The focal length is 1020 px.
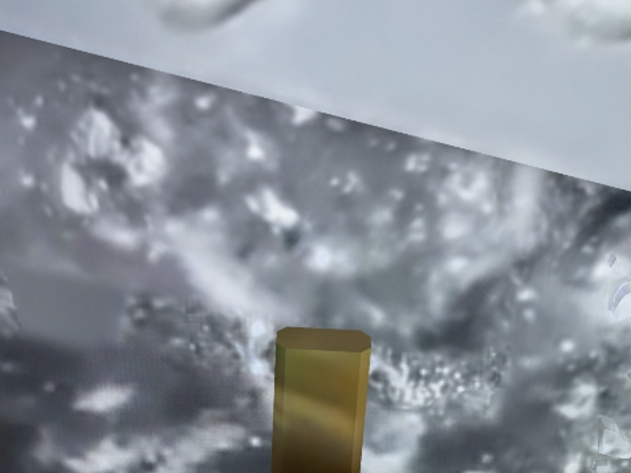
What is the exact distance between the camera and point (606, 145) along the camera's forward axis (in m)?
0.121

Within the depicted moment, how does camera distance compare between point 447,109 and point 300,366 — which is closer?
point 300,366

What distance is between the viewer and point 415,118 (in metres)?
0.120

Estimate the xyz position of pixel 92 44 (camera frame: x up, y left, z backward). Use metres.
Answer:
(0.022, 0.026, -0.117)

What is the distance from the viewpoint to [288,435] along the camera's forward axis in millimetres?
102

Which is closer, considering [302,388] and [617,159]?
[302,388]

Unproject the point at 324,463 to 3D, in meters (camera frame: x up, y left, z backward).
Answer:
(-0.023, -0.001, -0.103)

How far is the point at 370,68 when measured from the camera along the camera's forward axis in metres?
0.118

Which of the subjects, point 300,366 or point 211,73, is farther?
point 211,73

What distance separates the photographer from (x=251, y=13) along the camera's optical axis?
11.5 cm

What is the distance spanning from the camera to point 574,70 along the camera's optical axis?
0.385 feet

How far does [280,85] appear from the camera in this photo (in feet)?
0.390

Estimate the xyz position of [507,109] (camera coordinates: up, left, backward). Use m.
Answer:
(0.015, -0.022, -0.120)

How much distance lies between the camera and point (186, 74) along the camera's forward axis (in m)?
0.118

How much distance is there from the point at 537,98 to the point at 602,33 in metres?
0.010

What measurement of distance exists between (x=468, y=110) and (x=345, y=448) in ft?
0.140

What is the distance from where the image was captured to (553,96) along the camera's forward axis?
0.390 feet

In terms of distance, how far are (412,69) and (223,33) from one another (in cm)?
2.2

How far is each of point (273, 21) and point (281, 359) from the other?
4.0cm

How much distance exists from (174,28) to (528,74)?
0.041m
